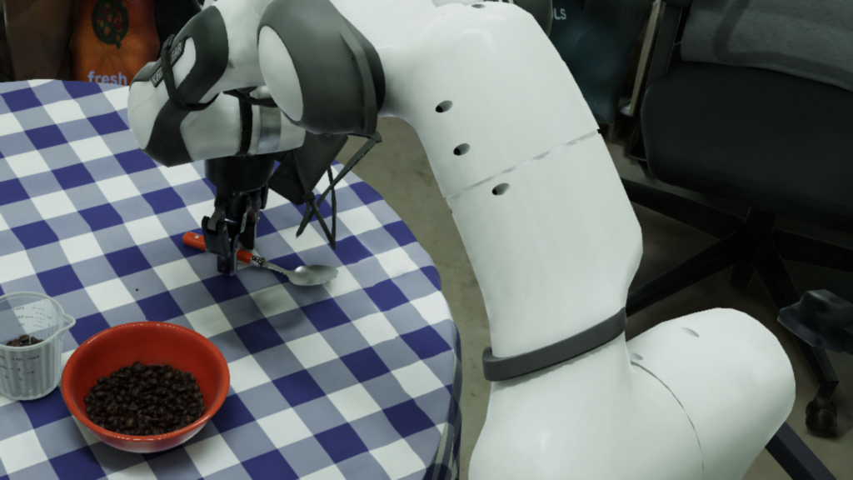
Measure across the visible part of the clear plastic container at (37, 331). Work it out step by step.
Physical span: about 10.6 cm
Edge pixels: (37, 292), (37, 398)
Span in pixels = 398 - 292 = 106 px
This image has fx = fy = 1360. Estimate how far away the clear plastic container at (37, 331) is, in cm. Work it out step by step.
Distance from the camera = focal length * physical span / span in pixels = 1360 * 10.6 / 106 = 136.0 cm
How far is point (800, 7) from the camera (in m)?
2.428
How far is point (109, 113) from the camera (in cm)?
175.5
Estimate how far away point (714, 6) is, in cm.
243.6
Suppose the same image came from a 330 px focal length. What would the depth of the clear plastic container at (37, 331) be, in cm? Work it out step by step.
Distance from the camera = focal length * physical span / span in pixels = 330 * 10.6 / 106 = 33.0 cm
